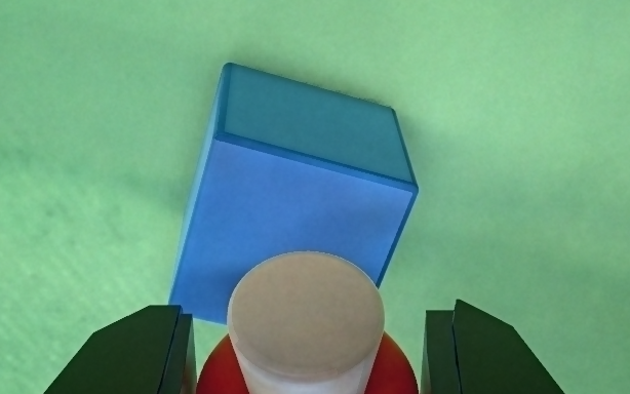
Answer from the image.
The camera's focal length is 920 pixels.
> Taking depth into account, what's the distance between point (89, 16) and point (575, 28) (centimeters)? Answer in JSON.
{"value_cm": 7.5}
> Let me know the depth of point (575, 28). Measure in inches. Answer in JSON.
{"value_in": 5.7}
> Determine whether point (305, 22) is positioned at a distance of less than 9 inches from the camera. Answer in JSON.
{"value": true}
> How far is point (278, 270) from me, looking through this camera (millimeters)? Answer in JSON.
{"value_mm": 98}
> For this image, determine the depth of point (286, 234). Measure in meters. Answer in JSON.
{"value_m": 0.128}
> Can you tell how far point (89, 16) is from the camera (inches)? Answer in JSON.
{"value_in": 5.6}
